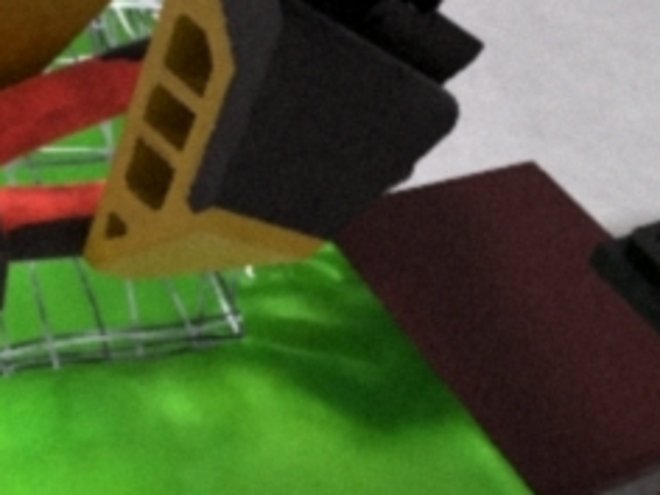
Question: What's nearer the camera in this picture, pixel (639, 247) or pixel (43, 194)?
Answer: pixel (43, 194)

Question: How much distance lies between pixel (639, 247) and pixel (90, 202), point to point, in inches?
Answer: 14 inches

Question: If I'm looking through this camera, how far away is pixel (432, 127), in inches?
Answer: 9 inches

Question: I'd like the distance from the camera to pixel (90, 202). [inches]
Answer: 9 inches

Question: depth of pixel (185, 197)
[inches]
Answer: 8 inches

